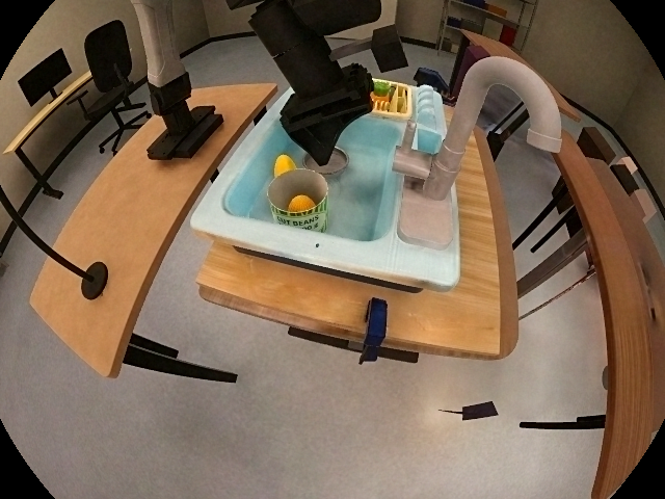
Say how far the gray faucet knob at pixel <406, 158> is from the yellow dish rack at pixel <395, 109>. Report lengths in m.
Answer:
0.178
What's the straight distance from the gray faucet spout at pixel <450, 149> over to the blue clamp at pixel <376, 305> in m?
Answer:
0.158
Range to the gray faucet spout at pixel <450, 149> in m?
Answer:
0.185
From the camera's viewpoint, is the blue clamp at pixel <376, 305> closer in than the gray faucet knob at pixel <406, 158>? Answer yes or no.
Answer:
No.
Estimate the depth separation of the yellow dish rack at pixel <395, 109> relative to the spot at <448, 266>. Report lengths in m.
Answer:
0.122
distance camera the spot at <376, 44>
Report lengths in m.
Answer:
0.166
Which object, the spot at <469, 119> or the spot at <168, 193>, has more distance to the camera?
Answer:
spot at <168, 193>
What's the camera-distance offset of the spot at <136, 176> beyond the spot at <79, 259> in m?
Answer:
0.108
